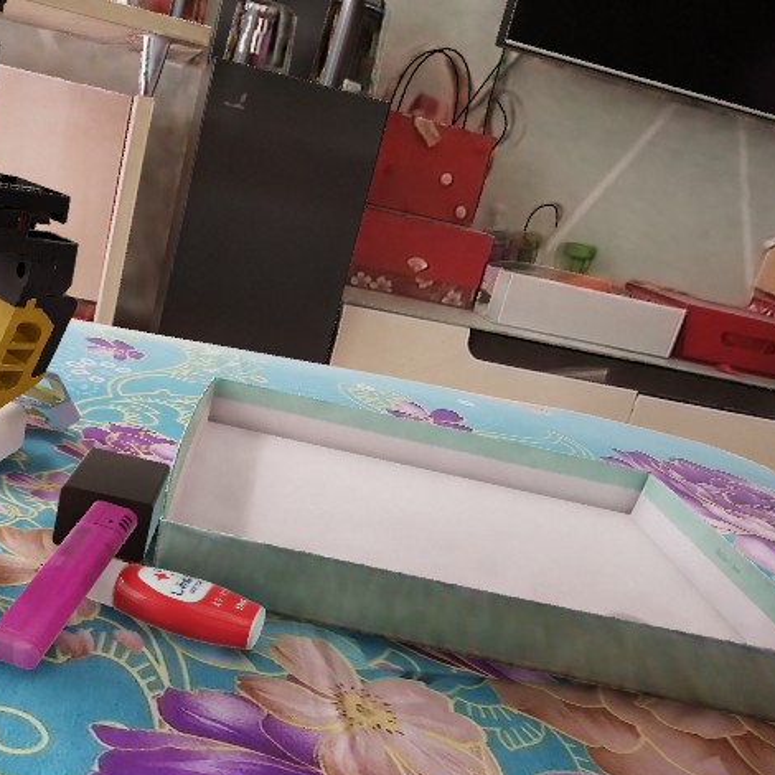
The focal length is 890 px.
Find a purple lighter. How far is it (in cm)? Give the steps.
Position in the image: (79, 571)
Edge pixels: (41, 568), (83, 600)
Apparent size = √((83 − 41)² + (600 − 568)²) = 53 px
True size ≈ 2.0 cm
Distance = focal length × true size ÷ apparent size = 890 × 2.0 ÷ 53 = 33.6 cm
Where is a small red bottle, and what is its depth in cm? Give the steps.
Position in the image: (197, 615)
Edge pixels: (115, 583), (260, 631)
Apparent size = √((260 − 115)² + (631 − 583)²) = 153 px
True size ≈ 5.7 cm
Distance = focal length × true size ÷ apparent size = 890 × 5.7 ÷ 153 = 33.2 cm
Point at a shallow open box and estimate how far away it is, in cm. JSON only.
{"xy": [594, 563], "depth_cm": 49.4}
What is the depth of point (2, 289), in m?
0.326
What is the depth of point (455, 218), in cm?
190.4
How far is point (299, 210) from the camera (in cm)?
158.8
